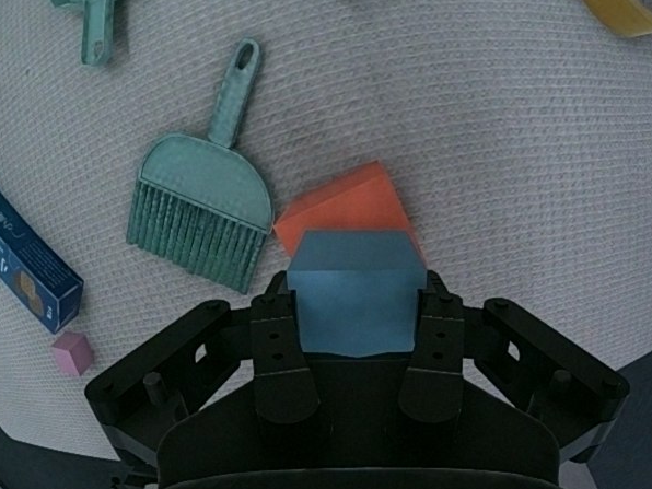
can u tell if the blue cracker box at pixel column 26, row 259 is left or right of gripper
a. right
b. left
=> b
how far to strafe and how far to raise or lower to aim at the green hand brush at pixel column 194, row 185
a. 123 mm to the right and 30 mm down
b. 123 mm to the left and 30 mm up
c. 123 mm to the left and 30 mm down
d. 123 mm to the right and 30 mm up
=> b
Suppose you drive the end effector forward by 50 mm. Would you still come up short of the pink cube at pixel column 69, row 360?
a. Yes
b. No
=> a
If the hand keeps moving straight where it points, how far until the fingertips are level with the blue cracker box at pixel column 26, row 259?
a. 78 mm
b. 26 mm
c. 37 mm
d. 54 mm
=> a
sideways offset the pink cube at pixel column 69, row 360 vs gripper
a. 307 mm to the right
b. 307 mm to the left
=> b
How far ahead of your fingertips is the green hand brush, counting only the way the gripper faces?
a. 105 mm
b. 28 mm
c. 54 mm
=> a
